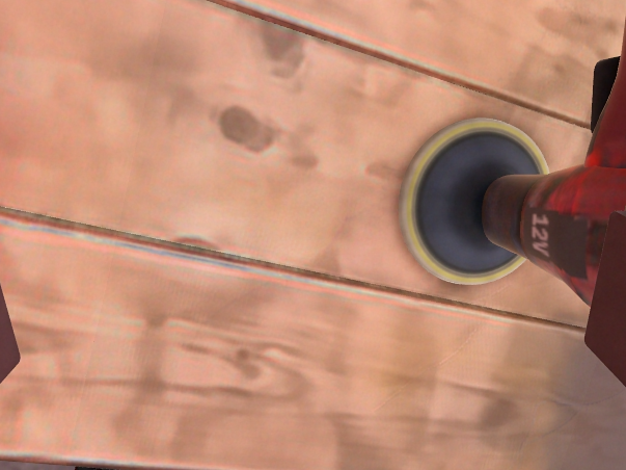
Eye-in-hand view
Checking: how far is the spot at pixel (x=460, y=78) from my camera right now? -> It's 27.7 centimeters away.
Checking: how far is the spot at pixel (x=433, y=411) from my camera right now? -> It's 31.1 centimeters away.
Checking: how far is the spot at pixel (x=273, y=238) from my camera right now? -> It's 26.7 centimeters away.
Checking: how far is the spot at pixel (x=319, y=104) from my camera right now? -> It's 26.1 centimeters away.
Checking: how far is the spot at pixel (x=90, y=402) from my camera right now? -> It's 25.9 centimeters away.
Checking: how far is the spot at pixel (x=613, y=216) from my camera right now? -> It's 7.3 centimeters away.
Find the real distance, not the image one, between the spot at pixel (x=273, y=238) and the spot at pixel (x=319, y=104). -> My estimate is 7.5 centimeters.
